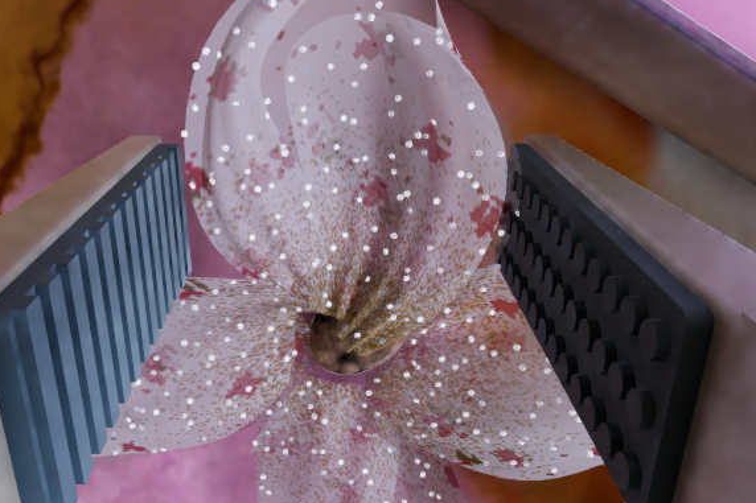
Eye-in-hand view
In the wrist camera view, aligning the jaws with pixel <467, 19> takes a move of one inch right and one inch up.
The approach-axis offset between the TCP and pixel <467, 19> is one inch.
